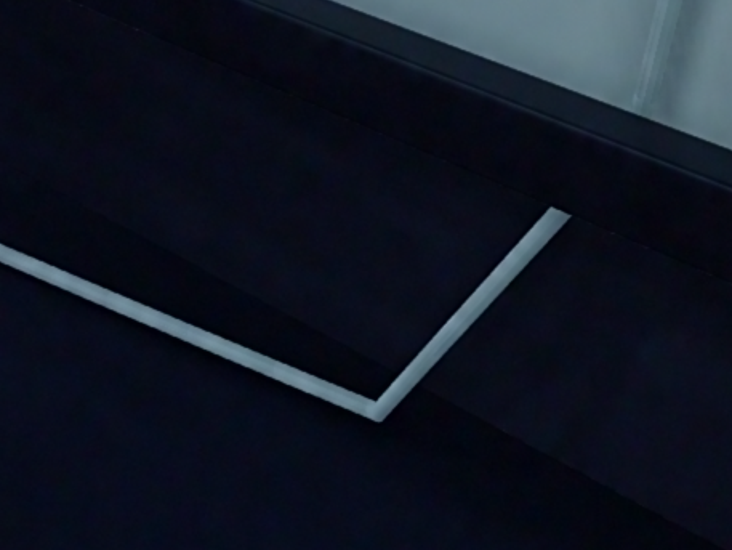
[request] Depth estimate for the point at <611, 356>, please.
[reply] Roughly 43.8 cm from the viewpoint.
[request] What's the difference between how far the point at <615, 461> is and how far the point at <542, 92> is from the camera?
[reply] 6.5 cm.
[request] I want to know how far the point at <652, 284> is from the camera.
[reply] It's about 41.9 cm away.
